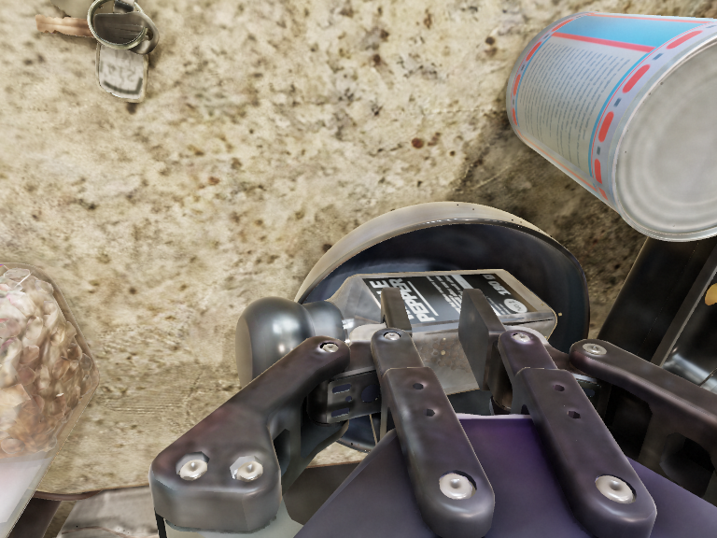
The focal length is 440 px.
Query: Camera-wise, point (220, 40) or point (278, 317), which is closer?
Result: point (278, 317)
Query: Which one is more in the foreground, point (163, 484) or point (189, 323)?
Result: point (163, 484)
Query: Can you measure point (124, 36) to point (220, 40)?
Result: 45 mm
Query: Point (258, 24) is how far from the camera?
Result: 222 mm
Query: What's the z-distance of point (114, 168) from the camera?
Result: 256 mm
